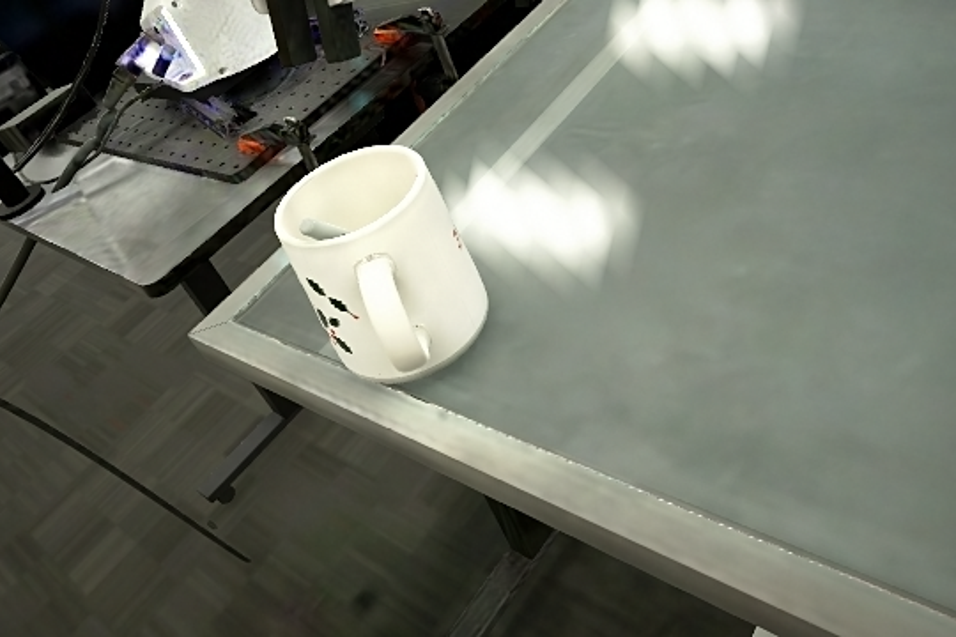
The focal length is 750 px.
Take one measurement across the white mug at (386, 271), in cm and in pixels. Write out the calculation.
True size ≈ 13.6 cm
Edges: (331, 161), (436, 371)
Size in pixels = √((436 - 331)² + (371 - 161)²) = 235 px
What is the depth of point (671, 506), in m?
0.33
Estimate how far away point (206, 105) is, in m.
0.85
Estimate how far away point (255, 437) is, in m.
1.95
